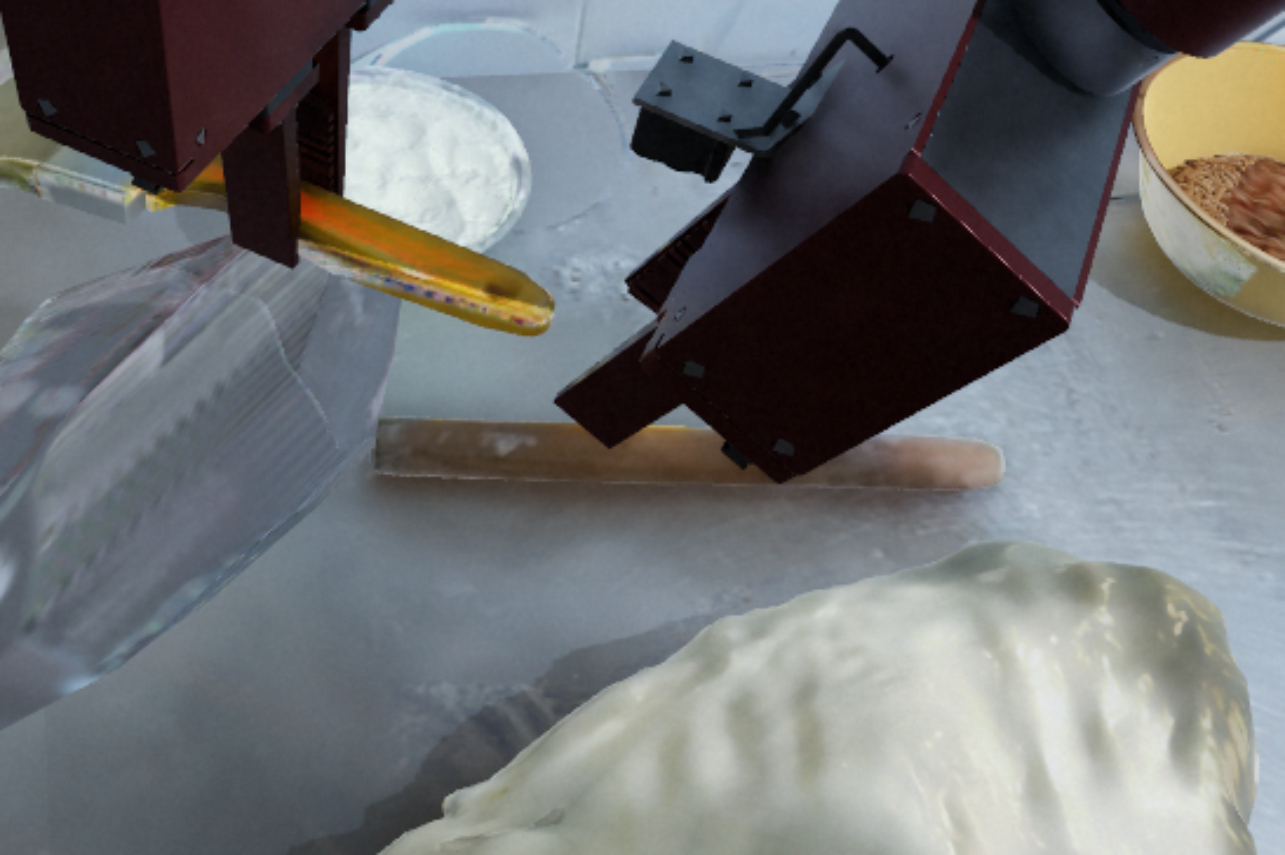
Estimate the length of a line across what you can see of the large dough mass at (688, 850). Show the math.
True span ~ 31.9 cm
Opposite edges: (378, 853), (1256, 846)
Apparent span = sqrt((1256 - 378)**2 + (853 - 846)**2) = 878 px
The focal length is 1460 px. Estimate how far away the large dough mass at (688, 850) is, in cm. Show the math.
Depth = focal length * true span / apparent span = 1460 * 31.9 / 878 = 53.0 cm
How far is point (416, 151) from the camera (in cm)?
76.9
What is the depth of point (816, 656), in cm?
54.0
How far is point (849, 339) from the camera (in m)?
0.29
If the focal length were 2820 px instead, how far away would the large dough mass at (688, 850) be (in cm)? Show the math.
Depth = focal length * true span / apparent span = 2820 * 31.9 / 878 = 102.5 cm
